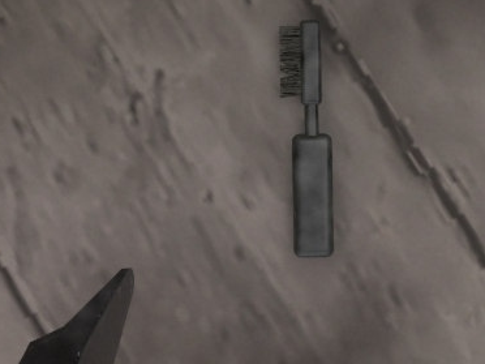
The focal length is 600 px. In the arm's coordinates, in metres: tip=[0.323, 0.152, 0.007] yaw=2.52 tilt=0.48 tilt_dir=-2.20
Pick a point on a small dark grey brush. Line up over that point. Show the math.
Small dark grey brush: at (308, 155)
Going straight down, the gripper lands at: (314, 216)
Gap right in the image ≈ -0.002 m
Gap up in the image ≈ 0.025 m
Image right, in the arm's axes = (cos(yaw), sin(yaw)) = (cos(2.52), sin(2.52)) = (-0.813, 0.582)
Image up, in the arm's axes = (-sin(yaw), cos(yaw)) = (-0.582, -0.813)
Move = gap right * image right + gap up * image up = -0.002 * (-0.813, 0.582) + 0.025 * (-0.582, -0.813) = (-0.013, -0.021) m
Goal = tip + move = (0.323, 0.152) + (-0.013, -0.021) = (0.310, 0.131) m
Length of the move = sqrt((-0.013)^2 + (-0.021)^2) = 0.025 m
Lined up to begin with (within 0.02 m)? 0.025 >= 0.02, so no
